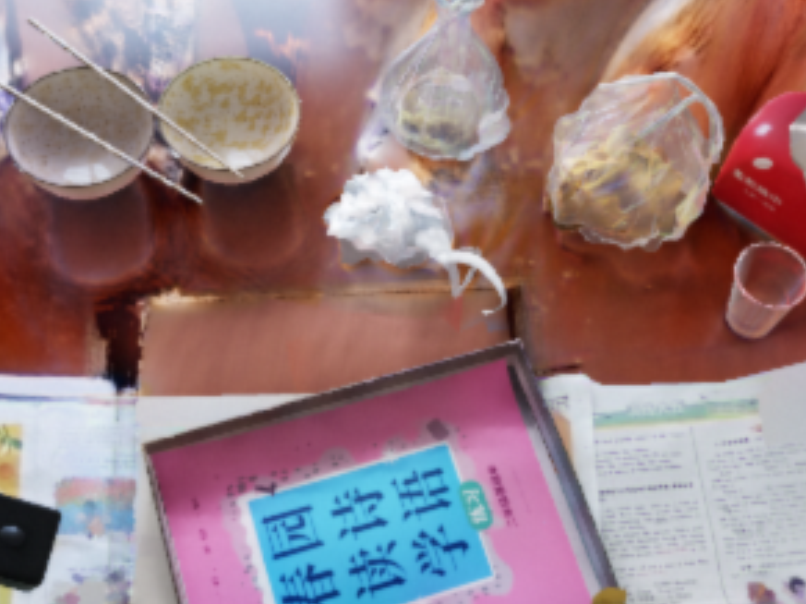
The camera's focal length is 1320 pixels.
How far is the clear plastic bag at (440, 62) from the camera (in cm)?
114.7
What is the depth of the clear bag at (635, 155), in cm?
109.2
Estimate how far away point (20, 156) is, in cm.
109.6
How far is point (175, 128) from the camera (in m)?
1.090
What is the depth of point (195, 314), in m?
1.084
